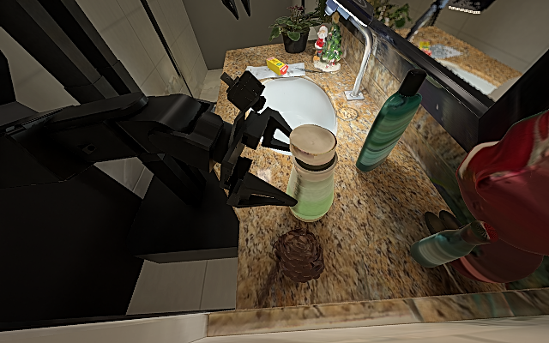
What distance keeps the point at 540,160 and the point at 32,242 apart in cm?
112.3

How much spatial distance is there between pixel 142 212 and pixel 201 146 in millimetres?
983

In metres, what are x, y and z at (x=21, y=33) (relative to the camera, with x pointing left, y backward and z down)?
(0.494, -0.349, -0.270)

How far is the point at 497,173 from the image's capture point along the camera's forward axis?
16.7cm

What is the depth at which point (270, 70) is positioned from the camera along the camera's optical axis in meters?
0.660

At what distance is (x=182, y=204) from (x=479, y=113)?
106.8 cm

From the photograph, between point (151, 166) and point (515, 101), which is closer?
point (515, 101)

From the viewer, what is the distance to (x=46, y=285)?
606 mm

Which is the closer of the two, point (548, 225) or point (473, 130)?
point (548, 225)

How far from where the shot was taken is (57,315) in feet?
2.051

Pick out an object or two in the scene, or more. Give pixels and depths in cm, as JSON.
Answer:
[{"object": "small bottle", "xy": [437, 252], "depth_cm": 22.5}, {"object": "pale green bottle", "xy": [310, 204], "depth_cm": 25.5}, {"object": "potted plant", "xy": [293, 45], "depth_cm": 70.7}, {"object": "steel faucet", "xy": [355, 92], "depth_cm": 50.7}, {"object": "dark green bottle", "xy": [395, 126], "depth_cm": 27.0}]

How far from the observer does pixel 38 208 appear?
1.980ft

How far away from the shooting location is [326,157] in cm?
19.5

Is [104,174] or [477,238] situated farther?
[104,174]

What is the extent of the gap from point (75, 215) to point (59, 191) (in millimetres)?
110

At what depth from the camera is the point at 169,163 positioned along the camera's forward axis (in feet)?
2.285

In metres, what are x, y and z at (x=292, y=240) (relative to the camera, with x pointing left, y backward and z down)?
(-0.021, -0.209, 0.081)

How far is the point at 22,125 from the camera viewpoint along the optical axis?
0.754ft
